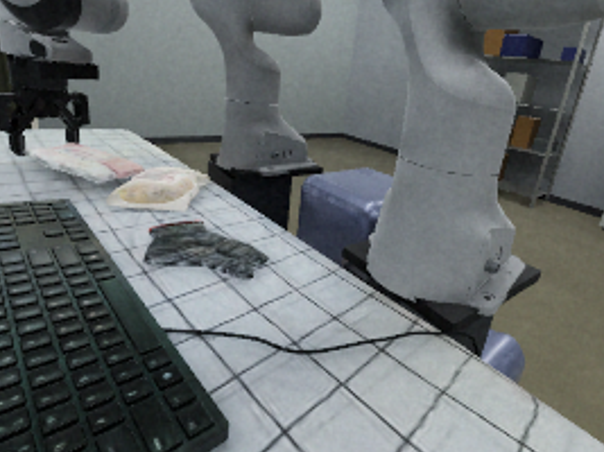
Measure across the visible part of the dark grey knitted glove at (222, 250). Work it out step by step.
Actual span ≈ 14.4 cm
Edges: (151, 239), (269, 258)
Span in pixels = √((269 - 151)² + (258 - 239)²) = 120 px
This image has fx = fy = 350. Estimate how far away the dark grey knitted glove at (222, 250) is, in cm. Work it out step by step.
Distance = focal length · actual span / span in pixels = 350 · 14.4 / 120 = 42.0 cm
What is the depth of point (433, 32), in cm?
33.5
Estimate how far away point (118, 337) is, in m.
0.259
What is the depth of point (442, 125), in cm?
33.1
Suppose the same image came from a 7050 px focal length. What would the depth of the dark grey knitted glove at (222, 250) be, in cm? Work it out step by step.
Distance = focal length · actual span / span in pixels = 7050 · 14.4 / 120 = 846.0 cm
